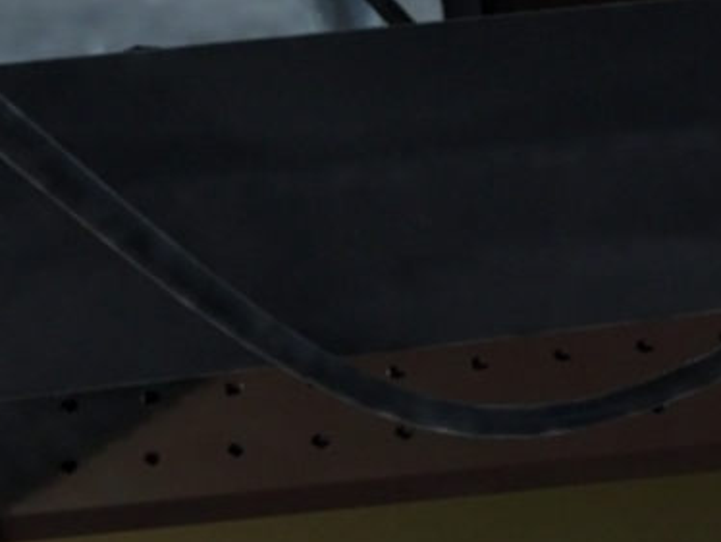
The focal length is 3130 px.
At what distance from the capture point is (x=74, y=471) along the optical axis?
3.086 ft

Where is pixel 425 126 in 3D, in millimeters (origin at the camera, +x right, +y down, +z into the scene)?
(9, -19, 414)

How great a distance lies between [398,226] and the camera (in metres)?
0.415

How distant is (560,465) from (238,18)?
0.551 feet

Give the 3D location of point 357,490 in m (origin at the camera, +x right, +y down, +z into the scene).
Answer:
(-0.001, 0.066, 0.934)

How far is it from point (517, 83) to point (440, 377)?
1.766 feet

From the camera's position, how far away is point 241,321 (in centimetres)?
37.6

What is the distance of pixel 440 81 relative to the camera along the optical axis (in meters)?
0.421

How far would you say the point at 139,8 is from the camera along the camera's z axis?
94.7 cm

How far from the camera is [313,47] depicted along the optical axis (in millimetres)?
424

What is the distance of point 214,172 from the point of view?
0.402 metres

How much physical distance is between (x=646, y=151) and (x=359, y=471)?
520 millimetres

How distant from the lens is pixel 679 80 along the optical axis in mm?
427

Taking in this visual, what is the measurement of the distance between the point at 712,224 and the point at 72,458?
1.750 feet

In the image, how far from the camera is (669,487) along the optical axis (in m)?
0.936

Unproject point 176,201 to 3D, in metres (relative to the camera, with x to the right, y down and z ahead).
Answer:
(-0.024, -0.009, 0.401)
